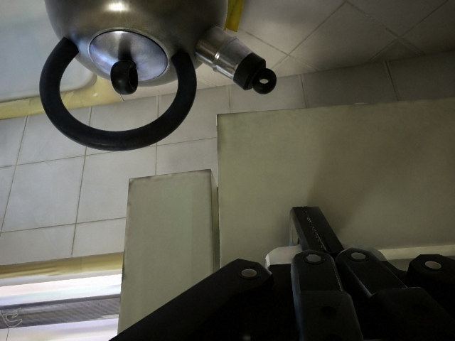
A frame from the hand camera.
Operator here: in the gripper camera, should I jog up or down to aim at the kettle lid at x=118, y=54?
Move the hand up.

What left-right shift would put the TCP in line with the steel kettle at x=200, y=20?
4.3 cm left to line up with the steel kettle at x=200, y=20.

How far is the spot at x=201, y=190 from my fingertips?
I estimate 7.9 cm.

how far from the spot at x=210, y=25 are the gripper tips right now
32.1 cm.

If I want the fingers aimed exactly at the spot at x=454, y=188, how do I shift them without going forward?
Roughly 6.4 cm right and 1.1 cm up.

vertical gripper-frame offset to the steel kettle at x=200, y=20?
Go 7.6 cm up.

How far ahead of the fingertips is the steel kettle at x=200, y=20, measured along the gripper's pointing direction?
About 29.9 cm along the axis.

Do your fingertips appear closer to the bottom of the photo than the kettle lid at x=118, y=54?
Yes.

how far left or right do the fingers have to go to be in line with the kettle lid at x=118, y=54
Roughly 12.1 cm left.

